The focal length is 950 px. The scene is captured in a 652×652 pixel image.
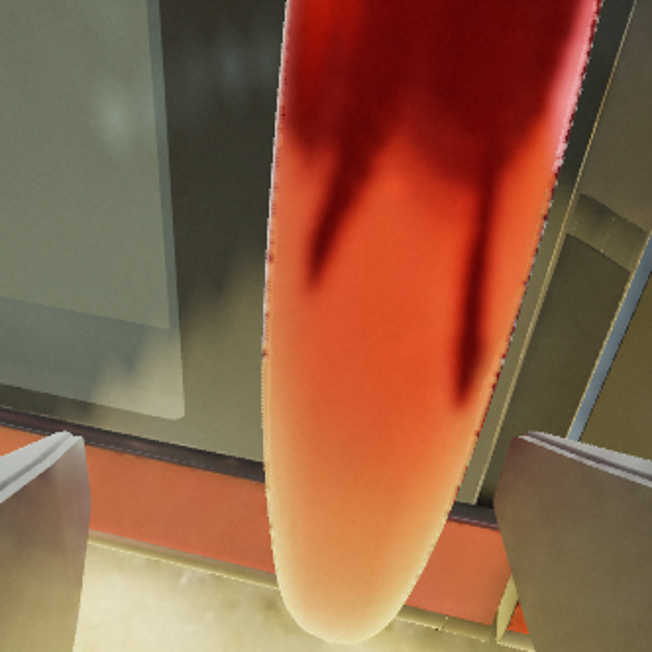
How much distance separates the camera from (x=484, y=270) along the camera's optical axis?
8.8cm

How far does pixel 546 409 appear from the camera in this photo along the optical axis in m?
0.168

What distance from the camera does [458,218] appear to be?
83mm

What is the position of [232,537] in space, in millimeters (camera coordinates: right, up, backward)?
(-21, -46, -212)

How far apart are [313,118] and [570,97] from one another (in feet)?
0.067

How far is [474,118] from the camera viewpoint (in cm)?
7.6

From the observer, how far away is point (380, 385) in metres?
0.099

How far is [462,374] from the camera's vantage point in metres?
0.098

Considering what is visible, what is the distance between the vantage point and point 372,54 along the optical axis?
0.243 ft

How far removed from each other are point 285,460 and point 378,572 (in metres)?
0.026

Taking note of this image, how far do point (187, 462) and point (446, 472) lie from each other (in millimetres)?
93

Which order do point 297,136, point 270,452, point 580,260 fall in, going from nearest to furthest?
point 297,136
point 270,452
point 580,260

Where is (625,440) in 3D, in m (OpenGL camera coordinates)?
(0.050, -0.019, -0.170)

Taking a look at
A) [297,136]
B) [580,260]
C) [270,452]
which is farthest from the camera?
[580,260]

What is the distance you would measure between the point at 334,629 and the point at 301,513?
0.038 metres

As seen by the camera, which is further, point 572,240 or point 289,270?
point 572,240

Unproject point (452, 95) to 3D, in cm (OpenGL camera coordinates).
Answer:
(1.0, 1.8, -7.5)

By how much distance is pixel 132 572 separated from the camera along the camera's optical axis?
255mm

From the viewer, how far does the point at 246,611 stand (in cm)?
25.1

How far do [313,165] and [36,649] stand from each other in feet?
0.150

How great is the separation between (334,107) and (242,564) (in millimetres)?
159

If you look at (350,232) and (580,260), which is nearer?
(350,232)
